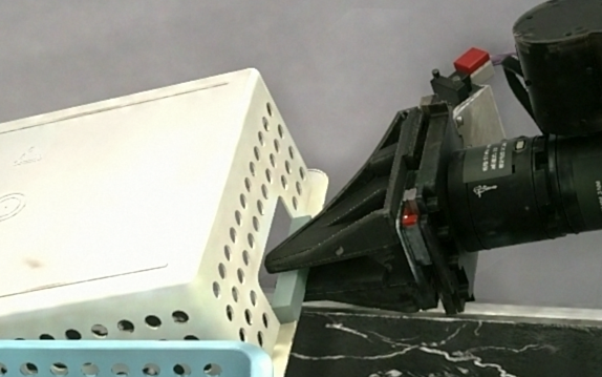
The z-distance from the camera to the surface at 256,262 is 908 millimeters.
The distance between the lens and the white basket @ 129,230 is 887 millimeters.
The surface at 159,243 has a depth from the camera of 867 millimeters.
